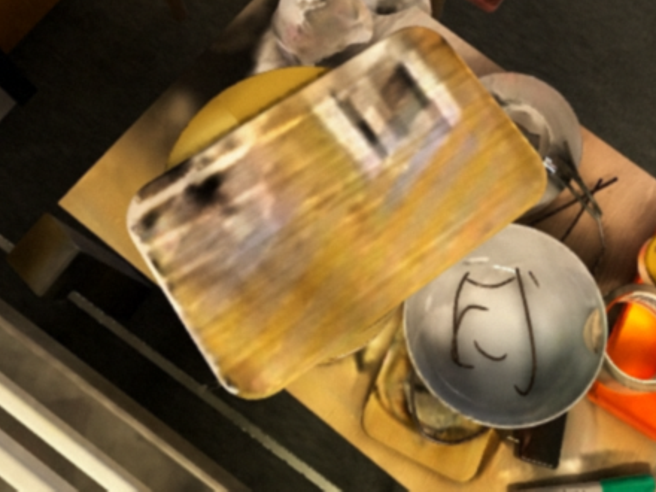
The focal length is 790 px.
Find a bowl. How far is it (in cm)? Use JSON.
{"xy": [567, 292], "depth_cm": 74.7}
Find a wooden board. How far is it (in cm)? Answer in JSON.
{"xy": [279, 194], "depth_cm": 49.1}
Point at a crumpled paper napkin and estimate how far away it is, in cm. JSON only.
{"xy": [310, 11], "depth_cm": 79.4}
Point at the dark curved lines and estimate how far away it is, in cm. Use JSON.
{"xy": [453, 340], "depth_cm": 73.3}
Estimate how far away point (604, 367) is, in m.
0.69
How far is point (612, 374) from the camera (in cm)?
68.6
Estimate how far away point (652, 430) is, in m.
0.72
